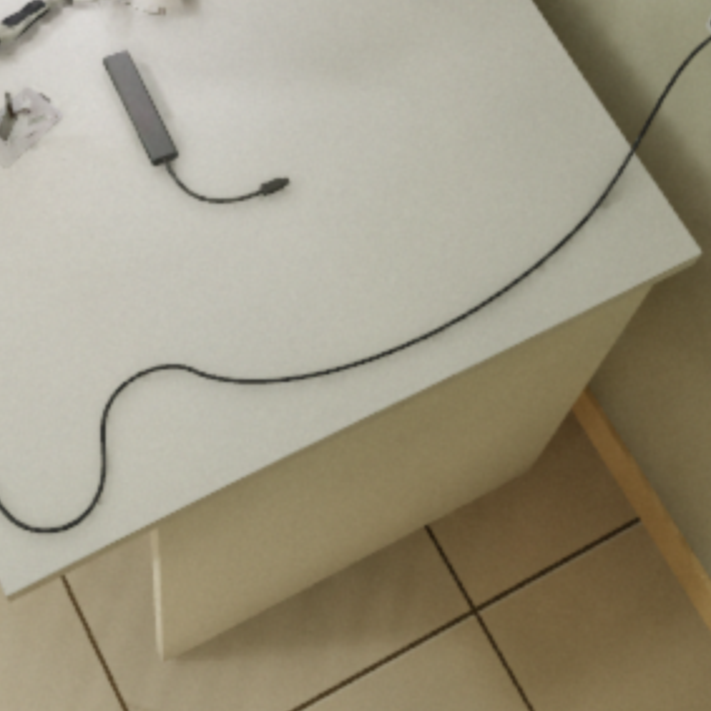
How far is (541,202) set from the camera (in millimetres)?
1551

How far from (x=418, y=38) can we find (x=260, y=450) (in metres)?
0.470

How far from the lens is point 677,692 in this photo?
2.172m

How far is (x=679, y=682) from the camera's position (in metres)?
2.177

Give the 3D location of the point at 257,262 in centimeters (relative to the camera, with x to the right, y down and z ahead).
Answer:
(-9.3, -8.8, 149.6)

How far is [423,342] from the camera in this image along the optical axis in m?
1.484

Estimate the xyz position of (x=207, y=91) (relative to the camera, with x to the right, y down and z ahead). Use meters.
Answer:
(-0.148, -0.263, 1.558)

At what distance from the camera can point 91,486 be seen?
1.404 meters

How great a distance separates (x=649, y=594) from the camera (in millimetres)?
2216

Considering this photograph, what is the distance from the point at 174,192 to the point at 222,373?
0.624 ft

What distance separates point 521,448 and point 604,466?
0.242m

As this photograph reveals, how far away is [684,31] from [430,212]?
0.330 m

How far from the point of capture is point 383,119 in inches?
61.68

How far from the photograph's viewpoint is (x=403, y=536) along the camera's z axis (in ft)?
7.232

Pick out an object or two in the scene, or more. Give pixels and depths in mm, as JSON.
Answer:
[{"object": "dark grey adapter", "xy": [146, 114], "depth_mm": 1528}, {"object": "metal stand", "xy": [38, 106], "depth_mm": 1531}]
